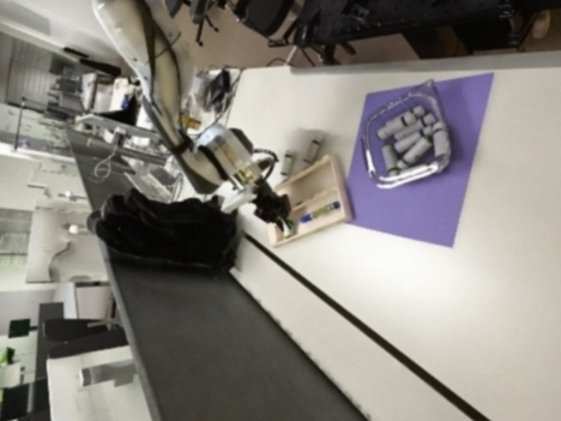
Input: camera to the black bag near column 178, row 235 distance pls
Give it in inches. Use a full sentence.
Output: Looking through the camera, the black bag near column 178, row 235 is about 35.6 in away.
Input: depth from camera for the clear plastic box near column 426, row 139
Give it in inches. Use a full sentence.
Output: The camera is separated from the clear plastic box near column 426, row 139 by 21.2 in.
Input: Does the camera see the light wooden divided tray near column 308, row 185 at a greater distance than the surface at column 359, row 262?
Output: Yes.
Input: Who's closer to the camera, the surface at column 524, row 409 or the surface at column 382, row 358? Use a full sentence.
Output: Of the two, the surface at column 524, row 409 and the surface at column 382, row 358, the one nearest the camera is the surface at column 524, row 409.
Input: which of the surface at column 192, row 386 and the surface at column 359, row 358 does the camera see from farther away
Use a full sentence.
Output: Measured from the camera, the farther of the surface at column 192, row 386 and the surface at column 359, row 358 is the surface at column 359, row 358.
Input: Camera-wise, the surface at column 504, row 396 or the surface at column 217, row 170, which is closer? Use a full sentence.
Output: Of the surface at column 217, row 170 and the surface at column 504, row 396, the one nearer the lens is the surface at column 504, row 396.
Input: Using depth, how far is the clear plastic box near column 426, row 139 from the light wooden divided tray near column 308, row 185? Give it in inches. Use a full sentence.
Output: The estimated distance from the light wooden divided tray near column 308, row 185 to the clear plastic box near column 426, row 139 is 13.8 in.
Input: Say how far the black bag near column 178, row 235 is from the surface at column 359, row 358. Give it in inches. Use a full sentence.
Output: Between the black bag near column 178, row 235 and the surface at column 359, row 358, the distance is 24.7 in.
